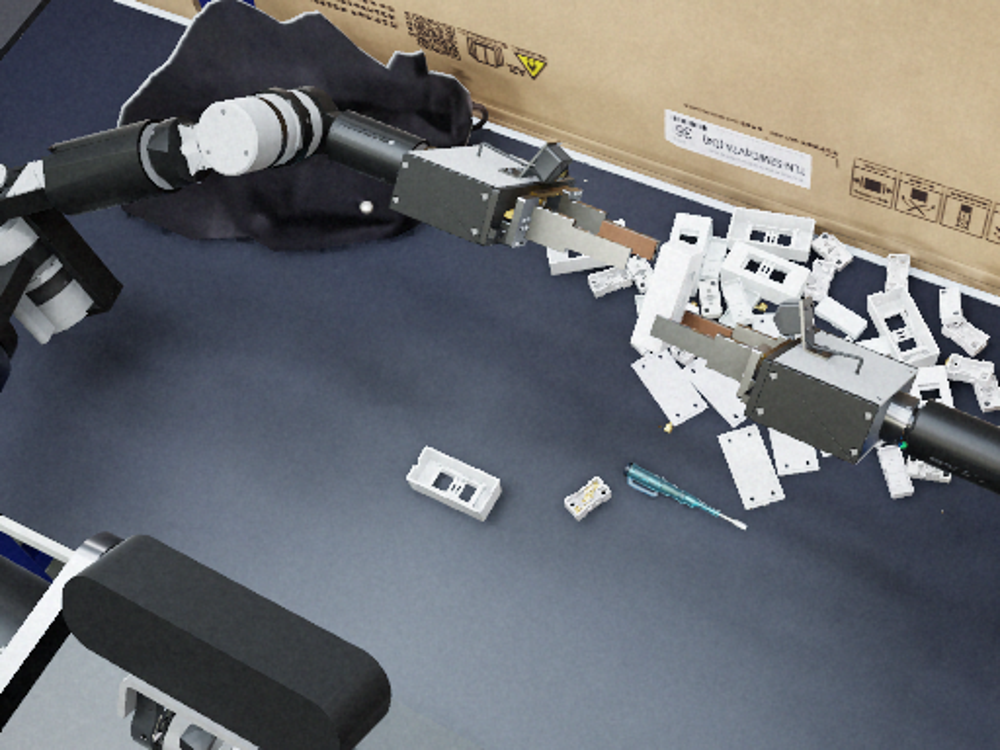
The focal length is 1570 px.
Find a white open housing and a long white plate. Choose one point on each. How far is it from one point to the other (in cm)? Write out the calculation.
White open housing: at (928, 352), depth ≈ 144.0 cm
Long white plate: at (750, 473), depth ≈ 140.3 cm
Difference across the image ≈ 20.1 cm
Depth difference = 144.0 − 140.3 = 3.7 cm
Total distance = √(difference across the image² + depth difference²) = √(20.1² + 3.7²) = 20.4 cm
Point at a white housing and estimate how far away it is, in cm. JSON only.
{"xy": [661, 295], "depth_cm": 113.7}
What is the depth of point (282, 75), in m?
1.553
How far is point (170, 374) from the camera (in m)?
1.534
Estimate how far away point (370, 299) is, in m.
1.548
